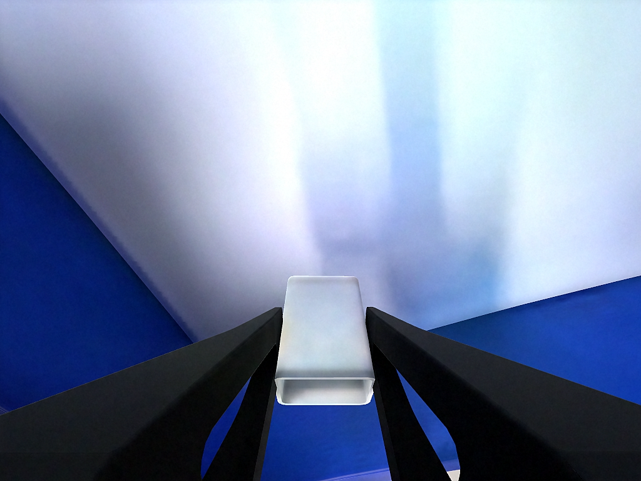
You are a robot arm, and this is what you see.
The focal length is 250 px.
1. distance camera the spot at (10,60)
120 mm.
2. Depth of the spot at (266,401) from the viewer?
73 mm.
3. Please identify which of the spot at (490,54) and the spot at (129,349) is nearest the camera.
The spot at (490,54).
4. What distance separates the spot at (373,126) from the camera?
136 mm.
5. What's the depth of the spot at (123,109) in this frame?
131 mm.
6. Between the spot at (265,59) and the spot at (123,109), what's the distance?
80 mm.
